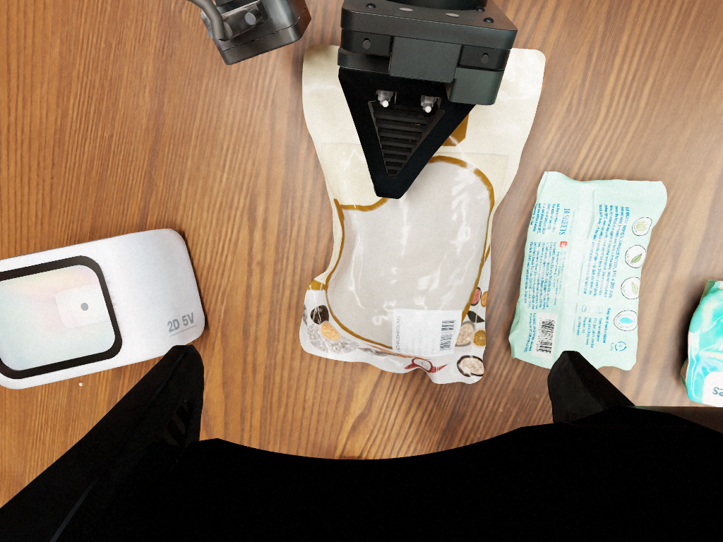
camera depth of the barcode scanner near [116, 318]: 11.5 inches.
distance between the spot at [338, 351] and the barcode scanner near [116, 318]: 6.0 inches.
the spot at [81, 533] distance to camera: 2.7 inches.
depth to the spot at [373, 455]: 13.4 inches.
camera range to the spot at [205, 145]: 12.7 inches.
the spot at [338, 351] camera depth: 12.1 inches.
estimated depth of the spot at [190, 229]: 13.3 inches.
